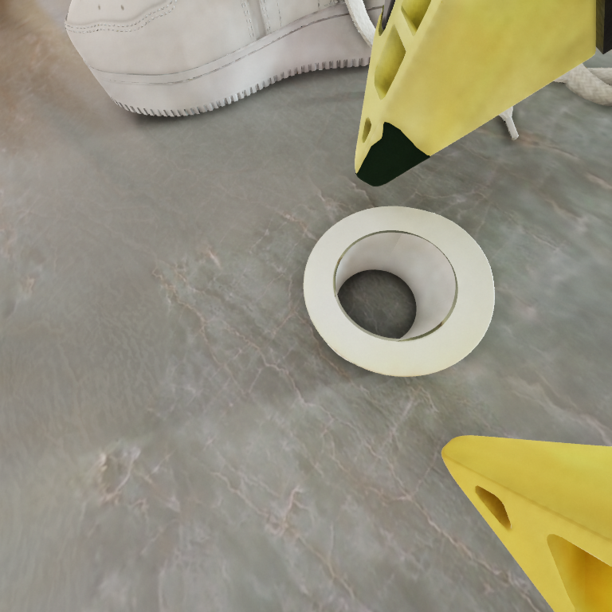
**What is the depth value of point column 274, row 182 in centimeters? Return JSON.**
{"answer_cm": 13.9}

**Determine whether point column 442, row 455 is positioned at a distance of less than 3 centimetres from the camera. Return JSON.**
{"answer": false}

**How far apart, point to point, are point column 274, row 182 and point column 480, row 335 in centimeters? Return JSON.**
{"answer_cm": 14.1}

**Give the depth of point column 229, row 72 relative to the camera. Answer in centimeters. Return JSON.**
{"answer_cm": 14.6}

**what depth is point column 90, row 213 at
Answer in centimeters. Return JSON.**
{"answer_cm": 15.5}

